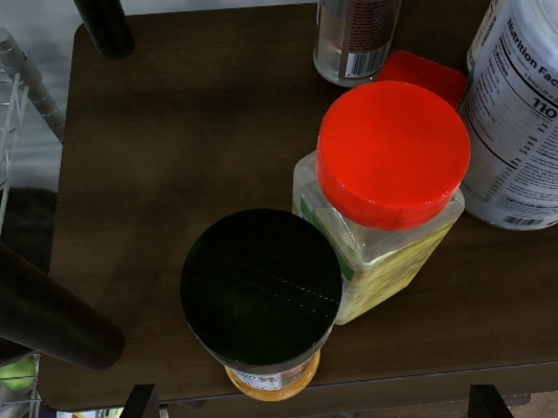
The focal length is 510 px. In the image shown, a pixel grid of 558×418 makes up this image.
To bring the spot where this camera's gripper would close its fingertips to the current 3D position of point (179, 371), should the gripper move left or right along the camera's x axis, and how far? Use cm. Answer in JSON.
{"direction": "left", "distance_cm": 6.7}

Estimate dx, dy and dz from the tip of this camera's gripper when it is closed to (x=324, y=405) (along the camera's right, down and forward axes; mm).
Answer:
(44, 183, 451)

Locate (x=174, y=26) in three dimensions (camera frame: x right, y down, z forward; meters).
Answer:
(-0.083, -0.144, 0.401)

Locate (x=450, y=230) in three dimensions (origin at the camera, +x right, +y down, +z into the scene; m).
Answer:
(0.111, 0.014, 0.324)

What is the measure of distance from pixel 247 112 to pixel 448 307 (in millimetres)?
191

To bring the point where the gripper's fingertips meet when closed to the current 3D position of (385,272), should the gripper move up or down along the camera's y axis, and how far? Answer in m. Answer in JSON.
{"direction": "up", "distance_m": 0.025}

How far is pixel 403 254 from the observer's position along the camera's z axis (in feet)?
0.698

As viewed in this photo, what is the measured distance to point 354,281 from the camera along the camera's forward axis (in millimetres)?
217

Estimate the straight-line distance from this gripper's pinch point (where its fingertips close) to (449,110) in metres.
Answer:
0.109

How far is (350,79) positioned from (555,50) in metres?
0.173

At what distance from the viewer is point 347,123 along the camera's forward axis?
18.4 centimetres

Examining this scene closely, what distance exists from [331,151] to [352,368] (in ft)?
0.520

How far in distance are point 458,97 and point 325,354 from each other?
0.163 metres

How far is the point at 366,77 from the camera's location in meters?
0.366

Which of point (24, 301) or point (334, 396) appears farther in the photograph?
point (334, 396)

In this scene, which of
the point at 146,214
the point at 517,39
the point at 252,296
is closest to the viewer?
the point at 252,296

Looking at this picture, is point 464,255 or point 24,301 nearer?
point 24,301

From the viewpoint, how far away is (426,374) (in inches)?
11.30

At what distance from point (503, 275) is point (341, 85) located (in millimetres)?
172

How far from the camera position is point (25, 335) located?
203 millimetres

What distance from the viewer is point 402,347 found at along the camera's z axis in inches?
11.55

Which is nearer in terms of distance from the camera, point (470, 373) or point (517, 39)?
point (517, 39)

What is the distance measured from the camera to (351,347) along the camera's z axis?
0.964 ft

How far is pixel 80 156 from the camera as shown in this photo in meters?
0.351

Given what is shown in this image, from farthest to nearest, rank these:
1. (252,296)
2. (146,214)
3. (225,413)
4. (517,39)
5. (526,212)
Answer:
(225,413)
(146,214)
(526,212)
(517,39)
(252,296)

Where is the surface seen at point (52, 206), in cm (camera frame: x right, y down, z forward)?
(-33.7, -0.4, 76.0)

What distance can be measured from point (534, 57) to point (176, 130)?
23.2 cm
